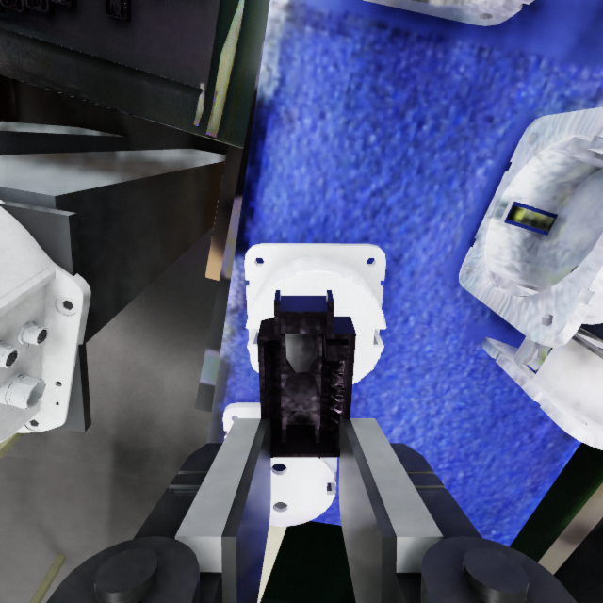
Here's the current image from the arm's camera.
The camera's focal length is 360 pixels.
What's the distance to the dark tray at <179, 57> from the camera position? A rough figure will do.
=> 0.31 m
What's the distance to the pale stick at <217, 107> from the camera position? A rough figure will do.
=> 0.32 m
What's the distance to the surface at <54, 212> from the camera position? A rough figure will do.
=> 0.26 m
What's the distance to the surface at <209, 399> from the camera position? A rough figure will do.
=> 0.20 m
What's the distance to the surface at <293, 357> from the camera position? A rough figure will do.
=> 0.07 m
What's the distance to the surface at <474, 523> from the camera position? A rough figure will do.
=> 0.17 m
